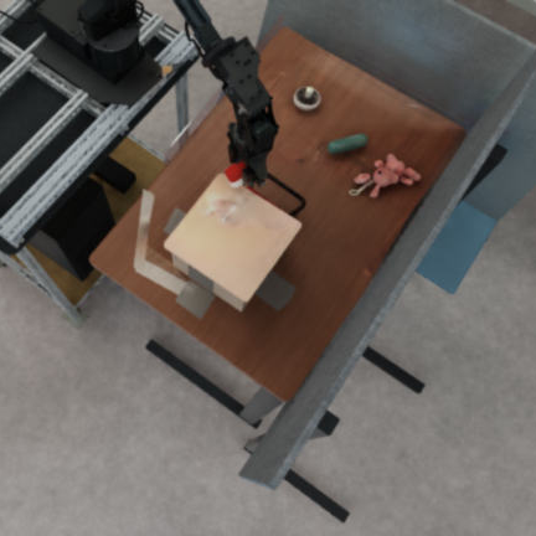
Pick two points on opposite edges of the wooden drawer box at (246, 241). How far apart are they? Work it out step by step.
Real size ≈ 19.2 cm
Edge pixels: (168, 250), (295, 236)
Size in pixels = √((295 - 168)² + (250 - 236)²) = 128 px
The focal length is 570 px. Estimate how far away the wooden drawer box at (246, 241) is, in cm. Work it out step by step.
Distance from the camera = focal length × real size / size in pixels = 570 × 19.2 / 128 = 85.5 cm
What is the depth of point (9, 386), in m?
1.574
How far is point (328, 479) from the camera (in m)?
1.506
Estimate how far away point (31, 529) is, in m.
1.460
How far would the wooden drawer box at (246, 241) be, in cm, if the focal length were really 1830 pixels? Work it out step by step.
Distance from the camera = focal length × real size / size in pixels = 1830 × 19.2 / 128 = 274.5 cm
